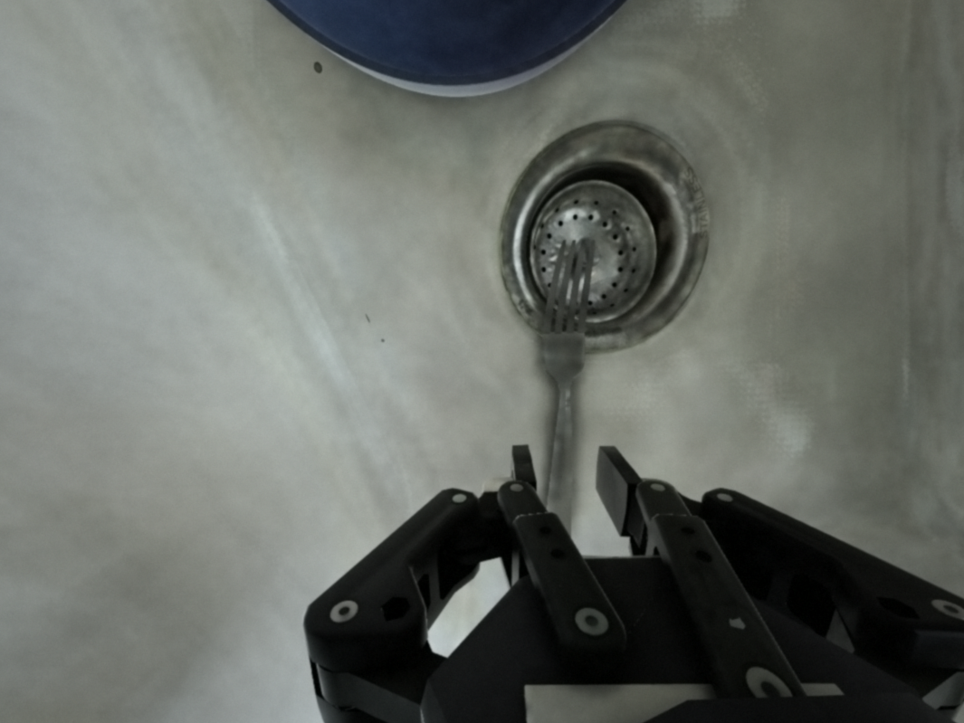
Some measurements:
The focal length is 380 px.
Operator: Determine the lateral and vertical displacement of the end effector required to align it with the large fork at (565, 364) in the gripper's own frame. Give it in millimetres.
Robot: 13 mm right, 34 mm up
Operator: Is the surface at (412, 506) leftwards compared to the claw? True or false?
Robot: true
Operator: Move the end effector until it points at the surface at (634, 85) — how far in each direction, sideways and vertical? Give it in millimetres.
Robot: 38 mm right, 168 mm up
